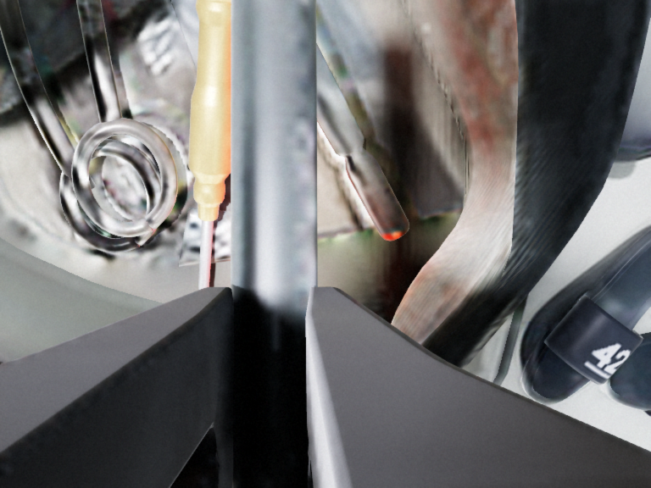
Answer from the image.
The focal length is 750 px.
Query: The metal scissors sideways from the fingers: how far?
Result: 6 centimetres left
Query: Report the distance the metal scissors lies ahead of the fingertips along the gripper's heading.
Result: around 10 centimetres
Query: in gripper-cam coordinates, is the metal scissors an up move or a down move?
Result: up
